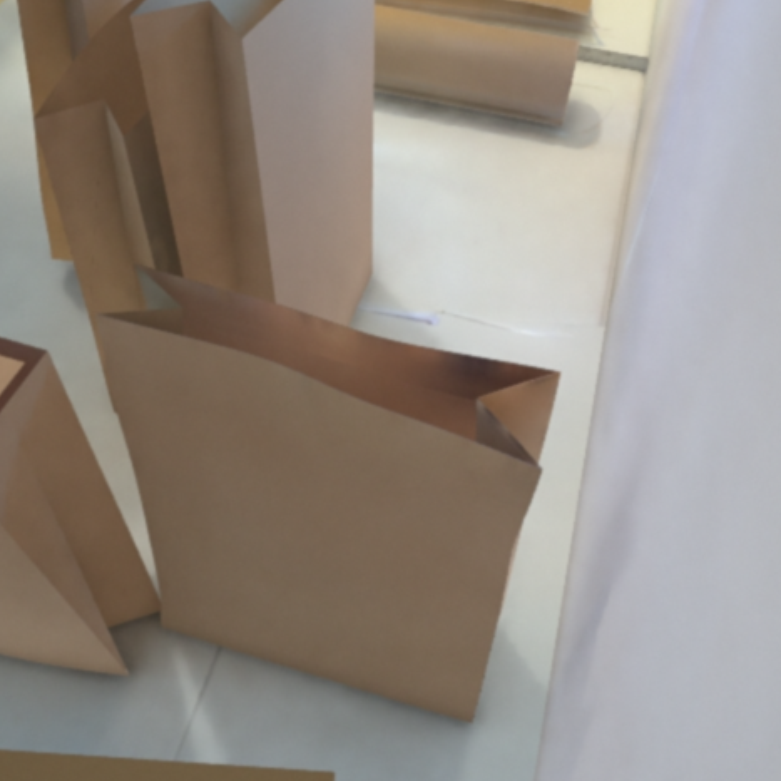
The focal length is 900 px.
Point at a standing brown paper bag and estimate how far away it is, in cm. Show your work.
Position in the image: (387, 527)
Edge pixels: (127, 448), (516, 547)
Size in pixels = √((516 − 127)² + (547 − 448)²) = 401 px
Real size ≈ 20.9 cm
Depth = focal length × real size / size in pixels = 900 × 20.9 / 401 = 46.9 cm
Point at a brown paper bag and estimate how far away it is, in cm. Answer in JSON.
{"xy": [263, 52], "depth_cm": 45.4}
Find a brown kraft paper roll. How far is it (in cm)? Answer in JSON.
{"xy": [460, 74], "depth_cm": 94.0}
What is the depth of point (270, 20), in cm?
45.0
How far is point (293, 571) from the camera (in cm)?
51.1
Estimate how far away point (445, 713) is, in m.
0.569
